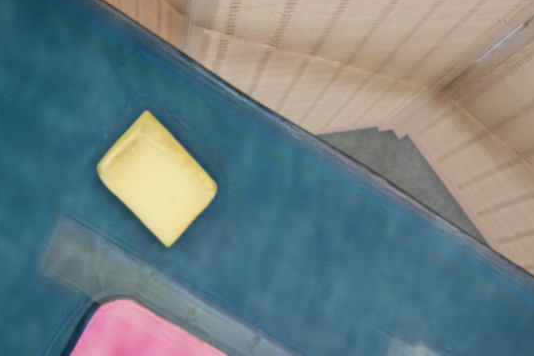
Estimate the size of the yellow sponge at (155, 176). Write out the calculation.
Real size ≈ 10.8 cm
Edge pixels: (119, 139), (195, 217)
Size in the image = sqrt((195 - 119)^2 + (217 - 139)^2) = 109 px
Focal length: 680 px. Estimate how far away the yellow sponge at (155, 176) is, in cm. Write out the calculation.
Depth = focal length * real size / size in the image = 680 * 10.8 / 109 = 67.4 cm
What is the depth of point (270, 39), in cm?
88.4
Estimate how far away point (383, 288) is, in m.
0.691
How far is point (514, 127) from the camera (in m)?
1.159
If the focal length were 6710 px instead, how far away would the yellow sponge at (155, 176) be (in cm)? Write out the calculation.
Depth = focal length * real size / size in the image = 6710 * 10.8 / 109 = 664.8 cm
